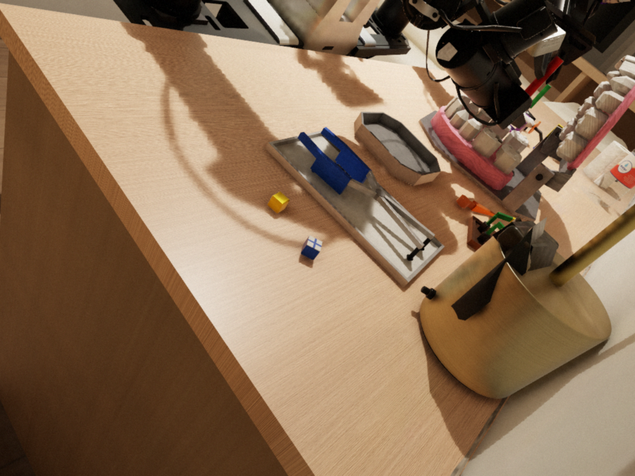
**Question:** What is the distance between the green angular clamp at (x=482, y=226) and the brown cylinder at (x=497, y=347), measured point to point?
**Answer:** 26.4 centimeters

**Question:** What is the distance between the dish at (x=386, y=143) and the forceps at (x=338, y=175), measured point to point?
**Answer:** 19.5 centimeters

**Question:** What is the distance between the spot at (x=63, y=470) and the spot at (x=280, y=454), measured point to point?
**Answer:** 56.6 centimeters

**Question:** What is the distance between the spot at (x=52, y=185) and the spot at (x=259, y=426), measured point to point?
**Answer:** 31.9 centimeters

